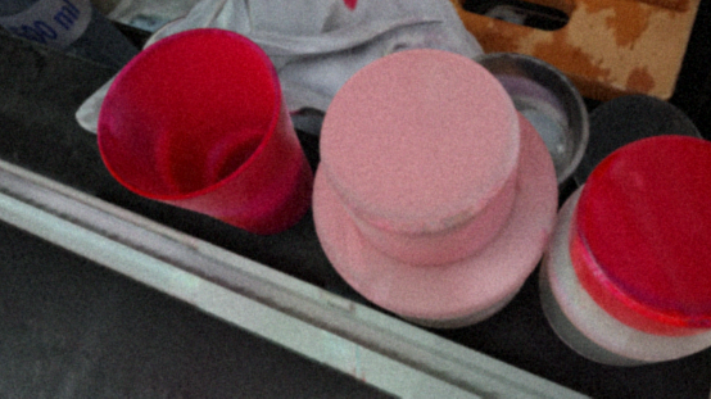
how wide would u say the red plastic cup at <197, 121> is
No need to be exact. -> 8 centimeters
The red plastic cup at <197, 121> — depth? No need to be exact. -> 27 centimeters
